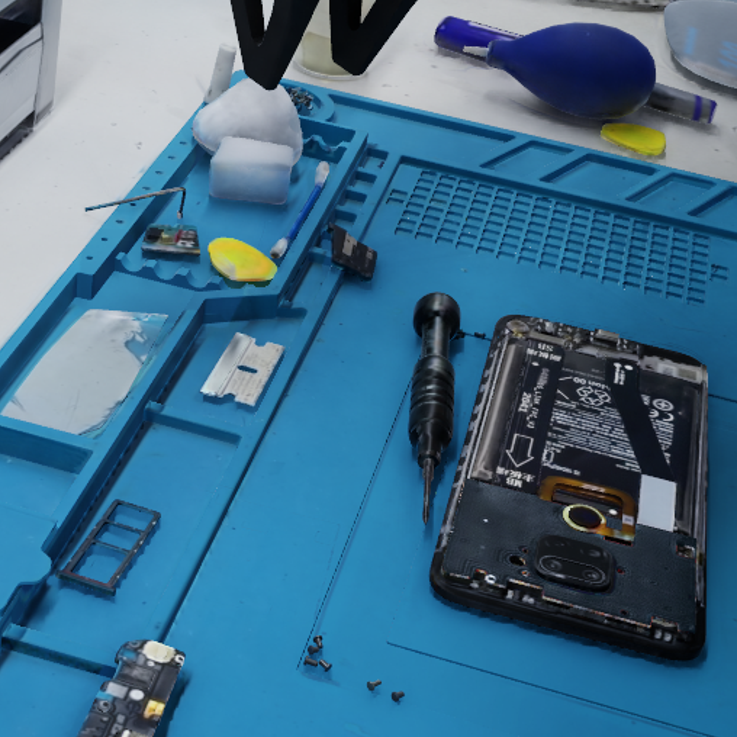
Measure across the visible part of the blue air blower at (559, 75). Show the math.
Real size: about 3.8 cm
Endpoints: (559, 24), (559, 110)
Apparent size = 110 - 24 = 86 px
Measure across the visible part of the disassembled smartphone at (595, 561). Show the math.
Real size: about 6.8 cm
Endpoints: (452, 524), (696, 588)
Apparent size = sqrt((696 - 452)^2 + (588 - 524)^2) = 252 px
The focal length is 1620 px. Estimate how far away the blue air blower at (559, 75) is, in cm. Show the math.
Distance from the camera = focal length * real size / apparent size = 1620 * 3.8 / 86 = 71.6 cm
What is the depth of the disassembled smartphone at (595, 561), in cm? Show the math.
Distance from the camera = focal length * real size / apparent size = 1620 * 6.8 / 252 = 43.7 cm
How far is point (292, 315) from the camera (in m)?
0.553
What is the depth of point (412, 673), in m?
0.413
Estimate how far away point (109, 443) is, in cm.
46.3
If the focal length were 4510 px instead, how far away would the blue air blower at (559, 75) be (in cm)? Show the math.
Distance from the camera = focal length * real size / apparent size = 4510 * 3.8 / 86 = 199.3 cm
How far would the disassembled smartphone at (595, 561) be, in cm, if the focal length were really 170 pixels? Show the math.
Distance from the camera = focal length * real size / apparent size = 170 * 6.8 / 252 = 4.6 cm
